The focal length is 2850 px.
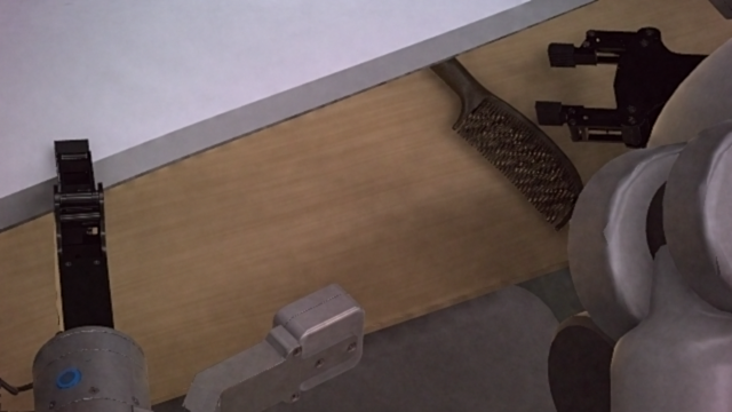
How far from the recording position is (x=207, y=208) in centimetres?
188.3

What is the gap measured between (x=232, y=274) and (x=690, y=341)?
546 millimetres

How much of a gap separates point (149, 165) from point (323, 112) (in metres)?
0.427

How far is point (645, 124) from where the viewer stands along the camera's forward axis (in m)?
1.954

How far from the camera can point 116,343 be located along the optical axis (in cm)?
139.2

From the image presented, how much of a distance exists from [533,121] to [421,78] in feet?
0.290

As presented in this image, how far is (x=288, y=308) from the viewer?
1.423 metres

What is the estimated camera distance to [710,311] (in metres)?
1.394

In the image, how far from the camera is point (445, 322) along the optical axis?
91.58 inches

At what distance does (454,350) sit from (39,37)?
78.1 cm

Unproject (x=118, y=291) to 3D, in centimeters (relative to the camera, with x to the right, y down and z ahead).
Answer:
(-15.9, 5.5, 183.3)

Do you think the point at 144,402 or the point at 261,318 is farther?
the point at 261,318

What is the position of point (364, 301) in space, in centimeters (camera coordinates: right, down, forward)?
(-0.1, 6.4, 190.4)

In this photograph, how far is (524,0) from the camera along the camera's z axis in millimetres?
1668

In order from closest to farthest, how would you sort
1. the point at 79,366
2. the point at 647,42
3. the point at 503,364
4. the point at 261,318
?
the point at 79,366, the point at 261,318, the point at 647,42, the point at 503,364

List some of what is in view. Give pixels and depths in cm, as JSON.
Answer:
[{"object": "dark brown comb", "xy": [455, 70], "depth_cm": 198.5}]

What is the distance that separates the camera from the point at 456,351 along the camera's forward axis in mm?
2318
